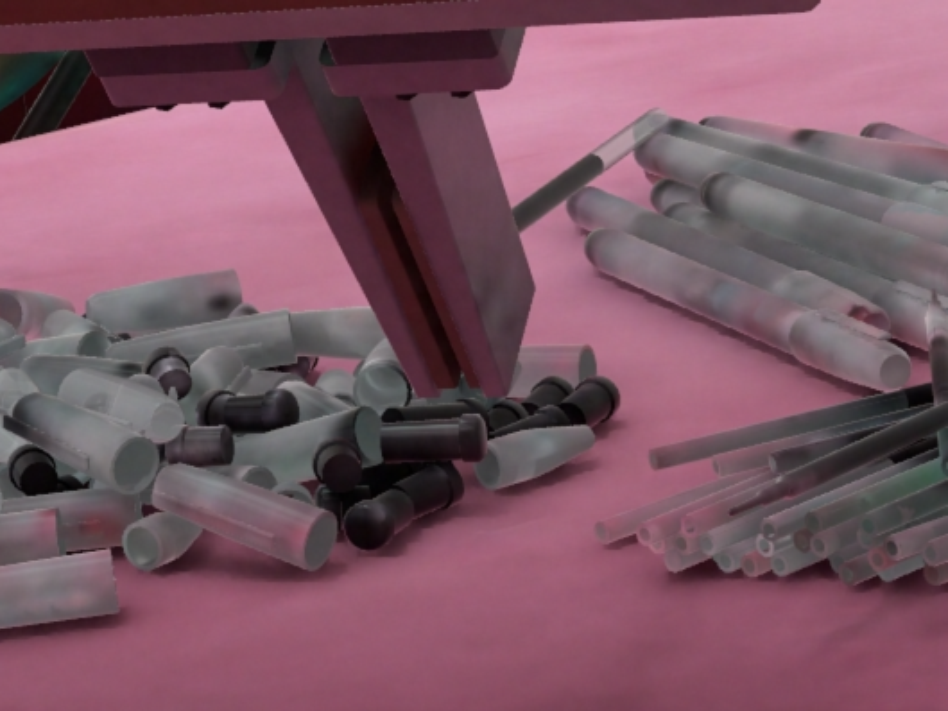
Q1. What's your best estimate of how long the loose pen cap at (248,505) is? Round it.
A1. It's about 3 cm long.

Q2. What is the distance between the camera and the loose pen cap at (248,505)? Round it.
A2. About 70 cm from the camera.

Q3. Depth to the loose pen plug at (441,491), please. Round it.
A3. Its depth is about 72 cm.

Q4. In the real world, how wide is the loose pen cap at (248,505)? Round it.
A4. It's about 1 cm across.

